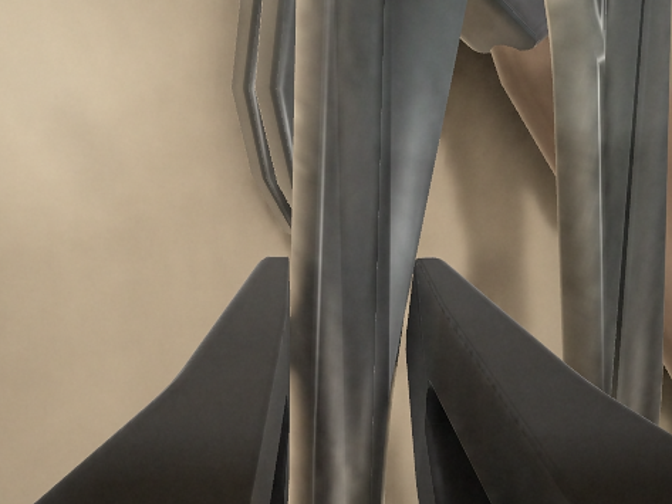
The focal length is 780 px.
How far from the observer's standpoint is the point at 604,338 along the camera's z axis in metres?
0.10

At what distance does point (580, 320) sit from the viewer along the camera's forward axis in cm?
10.7

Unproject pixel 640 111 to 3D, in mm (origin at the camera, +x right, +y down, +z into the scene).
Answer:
(37, -17, 98)

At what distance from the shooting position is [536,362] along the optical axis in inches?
2.40

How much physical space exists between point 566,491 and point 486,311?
0.03 m

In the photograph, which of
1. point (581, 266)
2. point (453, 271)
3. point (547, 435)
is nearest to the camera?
point (547, 435)

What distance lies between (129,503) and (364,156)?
5.4 centimetres

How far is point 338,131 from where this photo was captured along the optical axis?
85mm

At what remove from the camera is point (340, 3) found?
82 millimetres

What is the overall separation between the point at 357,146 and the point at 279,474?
0.118 ft

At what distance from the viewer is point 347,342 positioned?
90mm

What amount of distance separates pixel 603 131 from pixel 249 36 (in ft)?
0.20

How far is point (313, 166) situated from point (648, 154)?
4.4cm

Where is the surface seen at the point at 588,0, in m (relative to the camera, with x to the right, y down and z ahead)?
(0.030, -0.030, 0.094)

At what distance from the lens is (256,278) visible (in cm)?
7.9

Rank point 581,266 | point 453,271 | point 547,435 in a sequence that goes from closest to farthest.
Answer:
point 547,435 → point 453,271 → point 581,266

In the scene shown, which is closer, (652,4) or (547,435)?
(547,435)

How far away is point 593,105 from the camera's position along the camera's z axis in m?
0.10

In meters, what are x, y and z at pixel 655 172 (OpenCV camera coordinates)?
(0.041, -0.010, 0.102)

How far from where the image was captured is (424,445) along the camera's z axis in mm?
83

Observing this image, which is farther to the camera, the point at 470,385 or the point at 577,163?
the point at 577,163
